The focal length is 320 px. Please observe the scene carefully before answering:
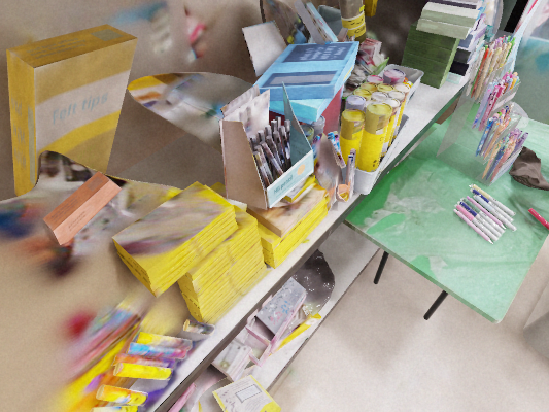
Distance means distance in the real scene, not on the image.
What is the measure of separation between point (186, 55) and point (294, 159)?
472mm

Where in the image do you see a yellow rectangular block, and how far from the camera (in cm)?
(184, 244), 43.5 cm

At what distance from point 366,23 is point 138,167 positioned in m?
0.93

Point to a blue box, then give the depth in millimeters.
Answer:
[329,60], 653 millimeters

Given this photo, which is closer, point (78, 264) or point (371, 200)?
point (78, 264)

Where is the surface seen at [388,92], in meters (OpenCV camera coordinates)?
(0.259, -0.257, 0.706)

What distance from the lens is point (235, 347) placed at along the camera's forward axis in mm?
913

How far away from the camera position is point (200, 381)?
0.93 meters

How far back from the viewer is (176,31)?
2.654 feet

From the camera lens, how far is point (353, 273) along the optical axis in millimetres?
1195

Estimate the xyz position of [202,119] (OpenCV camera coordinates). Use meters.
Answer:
(-0.133, -0.160, 0.603)

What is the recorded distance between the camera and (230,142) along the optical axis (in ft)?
1.71

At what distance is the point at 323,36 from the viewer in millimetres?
697

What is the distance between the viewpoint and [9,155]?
2.238ft

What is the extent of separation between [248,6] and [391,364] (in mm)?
1250

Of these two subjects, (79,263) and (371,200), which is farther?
(371,200)

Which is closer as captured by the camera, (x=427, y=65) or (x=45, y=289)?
(x=45, y=289)

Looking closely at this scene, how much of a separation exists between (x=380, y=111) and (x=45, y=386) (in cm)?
68.3

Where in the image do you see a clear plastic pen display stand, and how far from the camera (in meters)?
(464,143), 0.952 meters

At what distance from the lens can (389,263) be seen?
53.95 inches
